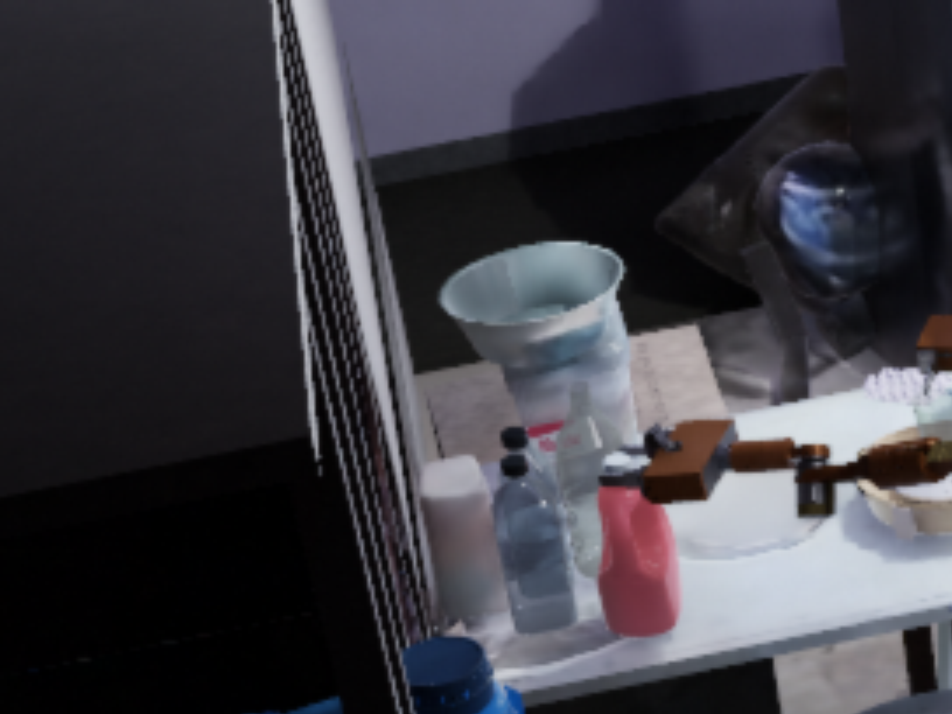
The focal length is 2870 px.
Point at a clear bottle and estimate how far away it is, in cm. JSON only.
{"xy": [523, 523], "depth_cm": 394.1}
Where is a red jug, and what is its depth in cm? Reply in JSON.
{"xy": [631, 607], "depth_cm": 394.5}
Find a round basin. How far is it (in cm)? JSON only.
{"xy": [544, 309], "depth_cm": 440.1}
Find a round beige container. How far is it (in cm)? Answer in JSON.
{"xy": [904, 519], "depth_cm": 406.9}
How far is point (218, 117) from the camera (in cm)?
244.8
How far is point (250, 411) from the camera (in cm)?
193.3
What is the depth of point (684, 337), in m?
4.856
